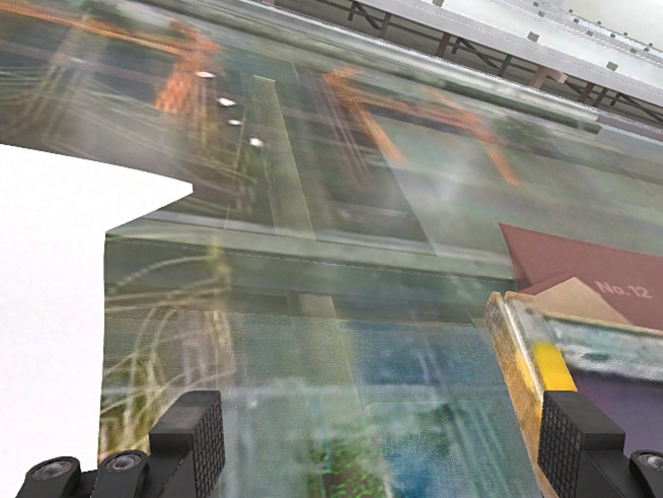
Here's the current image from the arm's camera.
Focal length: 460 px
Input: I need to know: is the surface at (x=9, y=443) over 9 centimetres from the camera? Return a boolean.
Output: true
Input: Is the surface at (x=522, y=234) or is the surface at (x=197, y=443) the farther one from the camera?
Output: the surface at (x=522, y=234)
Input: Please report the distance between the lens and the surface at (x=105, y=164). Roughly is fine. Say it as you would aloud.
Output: forty-two centimetres
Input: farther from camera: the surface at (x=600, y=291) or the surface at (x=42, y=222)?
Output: the surface at (x=600, y=291)
